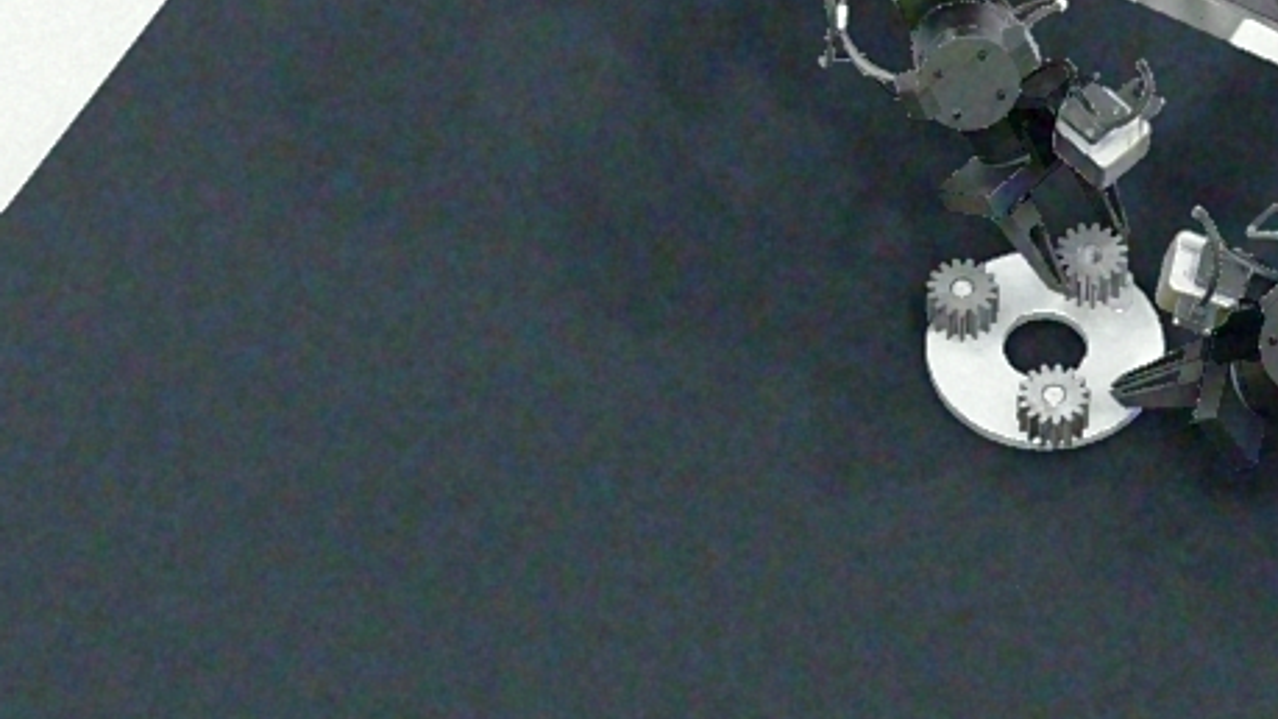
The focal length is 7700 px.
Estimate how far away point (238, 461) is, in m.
4.411
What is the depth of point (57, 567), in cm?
436.8
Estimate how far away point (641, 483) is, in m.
4.409
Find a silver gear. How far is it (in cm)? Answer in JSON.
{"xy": [1098, 274], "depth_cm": 440.9}
